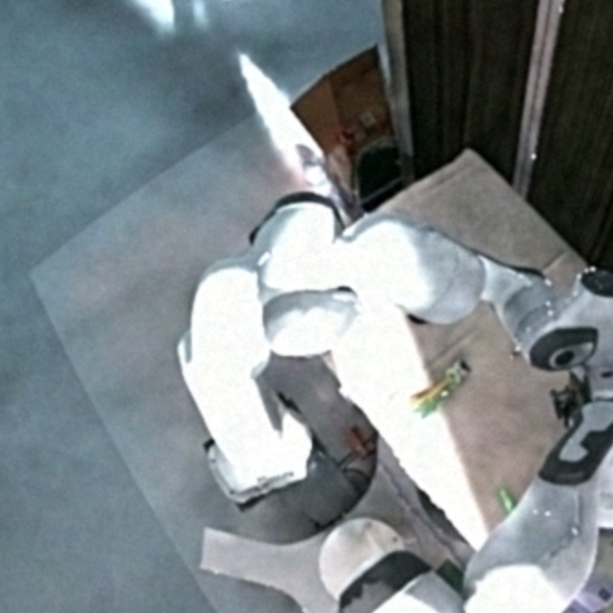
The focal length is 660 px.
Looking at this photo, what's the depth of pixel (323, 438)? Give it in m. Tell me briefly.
About 2.04 metres.
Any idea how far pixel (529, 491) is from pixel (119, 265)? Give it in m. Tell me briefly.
Somewhere around 2.09 metres.
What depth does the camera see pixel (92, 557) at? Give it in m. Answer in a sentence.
It's roughly 2.02 metres from the lens.
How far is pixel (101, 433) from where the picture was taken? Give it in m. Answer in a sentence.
The depth is 2.20 metres.
